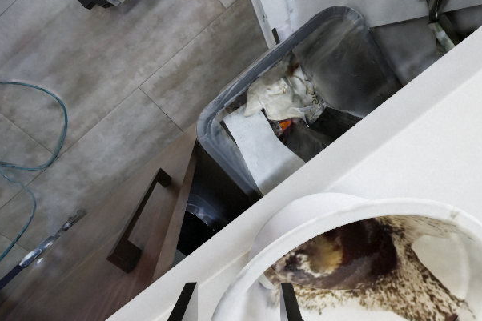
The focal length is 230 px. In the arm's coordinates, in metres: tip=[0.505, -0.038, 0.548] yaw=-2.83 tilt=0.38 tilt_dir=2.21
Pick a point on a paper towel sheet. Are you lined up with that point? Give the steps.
Paper towel sheet: pixel (264, 175)
Going straight down, the gripper lands at: (224, 104)
Offset right in the image ≈ 0.092 m
Offset up in the image ≈ -0.147 m
Image right, in the arm's axes = (cos(yaw), sin(yaw)) = (cos(-2.83), sin(-2.83)) = (-0.952, -0.307)
Image up, in the arm's axes = (-sin(yaw), cos(yaw)) = (0.307, -0.952)
Move = offset right · image right + offset up · image up = 0.092 · (-0.952, -0.307) + (-0.147) · (0.307, -0.952) = (-0.133, 0.112) m
Goal = tip + move = (0.505, -0.038) + (-0.133, 0.112) = (0.372, 0.074) m
Distance to move = √((-0.133)² + 0.112²) = 0.174 m
Lined up (within 0.02 m)? 0.174 ≥ 0.02, so no
